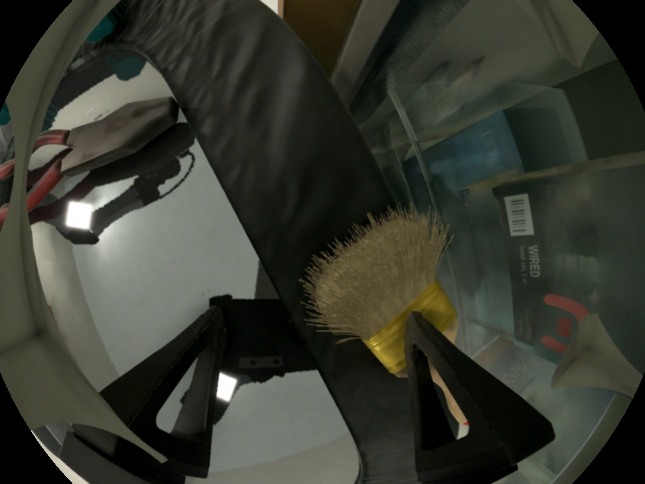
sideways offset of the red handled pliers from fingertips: 101 millimetres left.
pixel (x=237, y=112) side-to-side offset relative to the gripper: 37 millimetres left.
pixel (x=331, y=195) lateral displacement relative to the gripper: 7 millimetres right.
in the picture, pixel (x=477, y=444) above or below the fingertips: Below.
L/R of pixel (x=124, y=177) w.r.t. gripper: Left.
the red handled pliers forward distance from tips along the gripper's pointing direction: 30 millimetres.
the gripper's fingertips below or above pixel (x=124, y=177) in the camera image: Below.
